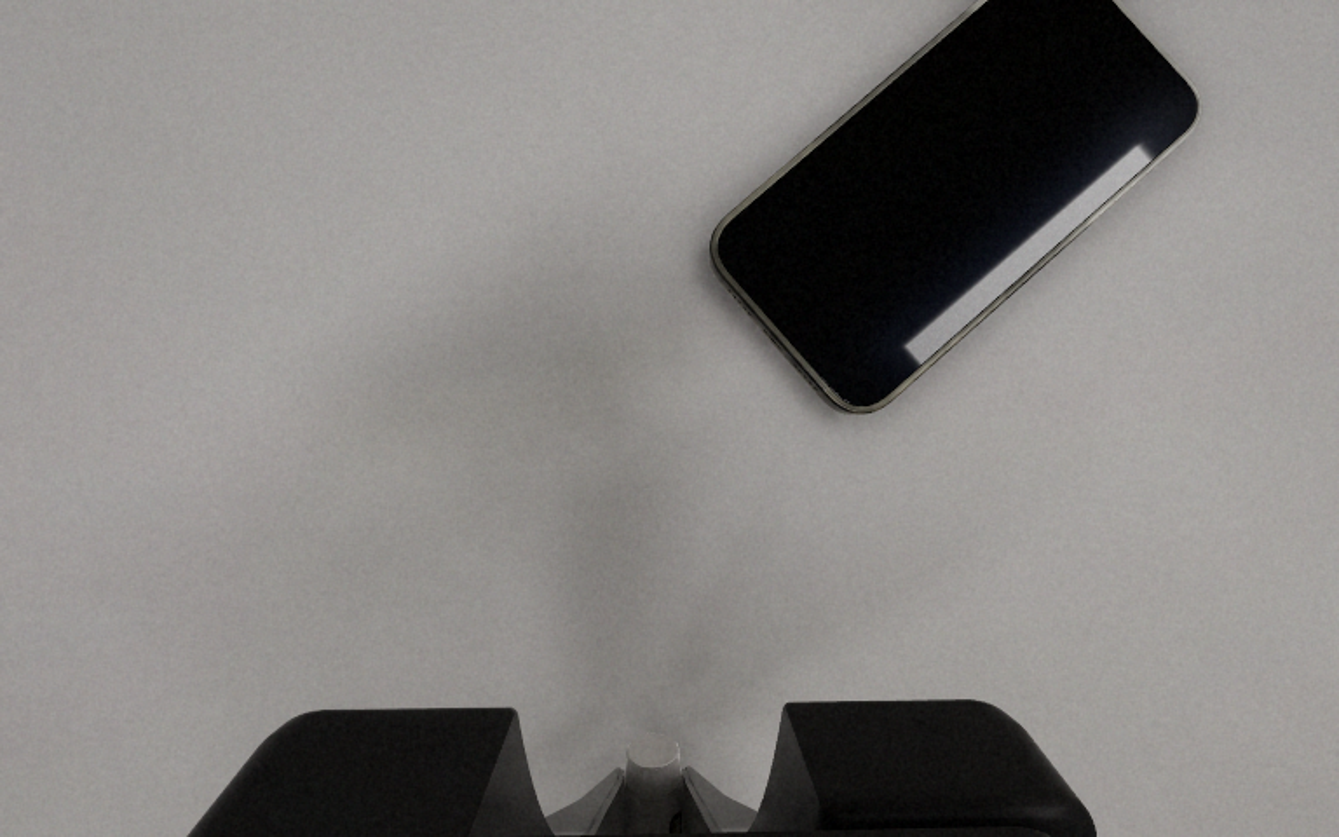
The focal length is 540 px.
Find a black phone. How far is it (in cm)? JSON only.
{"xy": [940, 225], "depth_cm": 16.2}
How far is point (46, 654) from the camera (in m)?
0.161
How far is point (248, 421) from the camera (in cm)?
16.5
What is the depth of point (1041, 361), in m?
0.171
